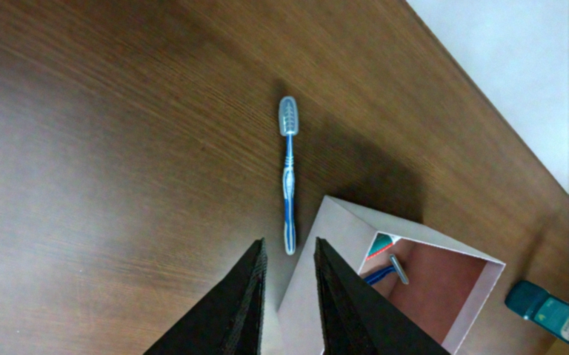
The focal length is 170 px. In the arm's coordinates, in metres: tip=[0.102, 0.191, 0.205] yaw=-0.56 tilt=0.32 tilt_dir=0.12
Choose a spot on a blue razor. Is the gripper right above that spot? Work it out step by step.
Blue razor: pixel (376, 276)
Going straight down, the gripper lands at: (263, 185)
Gap right in the picture ≈ 0.164 m
Gap up in the picture ≈ -0.156 m
Picture right, in the arm's axes = (cos(yaw), sin(yaw)) = (cos(-0.56), sin(-0.56)) = (0.847, -0.531)
Picture up, in the arm's axes = (-sin(yaw), cos(yaw)) = (0.531, 0.847)
Move = gap right × picture right + gap up × picture up = 0.164 × (0.847, -0.531) + (-0.156) × (0.531, 0.847) = (0.056, -0.219) m
New position = tip + move = (0.102, 0.191) + (0.056, -0.219) = (0.158, -0.028) m
Distance to move = √(0.056² + (-0.219)²) = 0.226 m
Lined up (within 0.02 m)? 0.226 ≥ 0.02, so no
